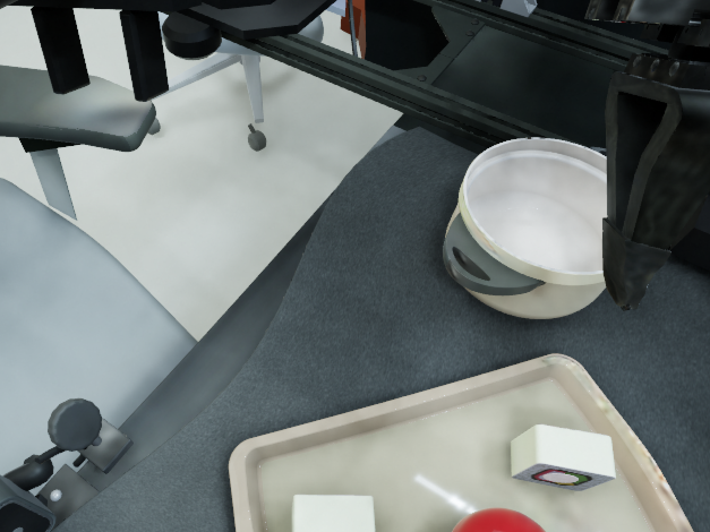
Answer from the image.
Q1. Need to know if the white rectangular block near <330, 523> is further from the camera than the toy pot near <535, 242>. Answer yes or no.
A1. no

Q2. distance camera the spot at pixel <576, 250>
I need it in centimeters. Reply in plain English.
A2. The spot at pixel <576, 250> is at a depth of 37.5 centimeters.

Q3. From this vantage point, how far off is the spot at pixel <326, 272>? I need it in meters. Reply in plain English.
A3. The camera sees the spot at pixel <326, 272> at a depth of 0.346 meters.

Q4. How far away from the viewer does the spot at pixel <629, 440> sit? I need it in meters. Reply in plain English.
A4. The camera sees the spot at pixel <629, 440> at a depth of 0.284 meters.

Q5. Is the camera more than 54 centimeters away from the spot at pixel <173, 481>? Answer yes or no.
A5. no

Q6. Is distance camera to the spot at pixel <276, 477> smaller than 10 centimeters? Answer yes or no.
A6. no

